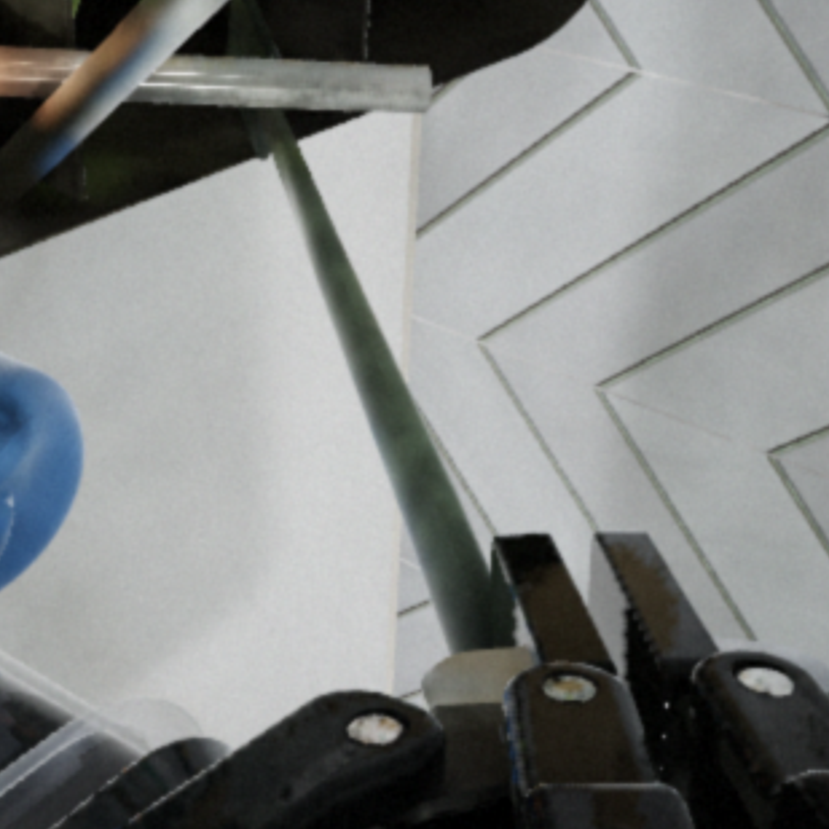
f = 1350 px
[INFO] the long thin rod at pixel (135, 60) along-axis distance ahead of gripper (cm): 6.0
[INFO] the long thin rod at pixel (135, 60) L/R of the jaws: left
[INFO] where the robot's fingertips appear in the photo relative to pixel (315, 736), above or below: above
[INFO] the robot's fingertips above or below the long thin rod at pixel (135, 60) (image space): below
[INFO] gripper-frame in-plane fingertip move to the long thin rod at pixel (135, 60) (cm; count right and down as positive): [-5.7, -6.4]
